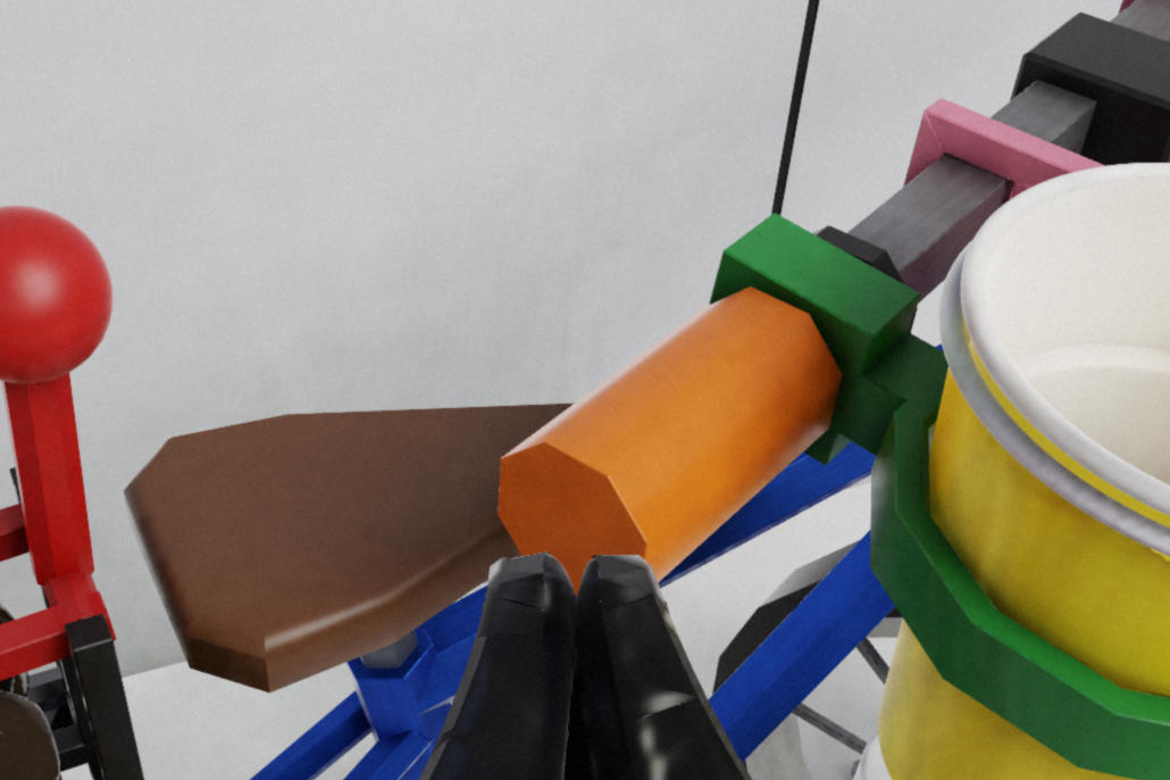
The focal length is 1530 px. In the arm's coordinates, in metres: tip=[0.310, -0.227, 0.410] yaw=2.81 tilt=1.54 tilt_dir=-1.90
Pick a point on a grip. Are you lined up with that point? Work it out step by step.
Grip: at (748, 418)
Where the gripper would land if it went straight down: below the picture
Offset right in the picture ~ 0.027 m
Offset up in the picture ~ 0.068 m
Picture right, in the arm's axes = (cos(yaw), sin(yaw)) = (cos(2.81), sin(2.81)) = (-0.946, 0.326)
Picture up, in the arm's axes = (-sin(yaw), cos(yaw)) = (-0.326, -0.946)
Move = offset right * picture right + offset up * picture up = 0.027 * (-0.946, 0.326) + 0.068 * (-0.326, -0.946) = (-0.048, -0.056) m
Target = tip + move = (0.310, -0.227) + (-0.048, -0.056) = (0.262, -0.283) m
Distance to move = sqrt((-0.048)**2 + (-0.056)**2) = 0.074 m
Lined up (within 0.02 m)? 0.074 >= 0.02, so no
